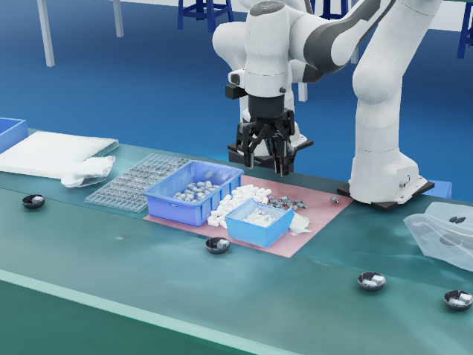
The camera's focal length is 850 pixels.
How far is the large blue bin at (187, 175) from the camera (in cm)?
234.0
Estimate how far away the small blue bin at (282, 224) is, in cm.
211.8
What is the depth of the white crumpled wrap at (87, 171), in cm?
243.3
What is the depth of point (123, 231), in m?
2.144
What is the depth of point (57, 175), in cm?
243.9
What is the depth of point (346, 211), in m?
2.190
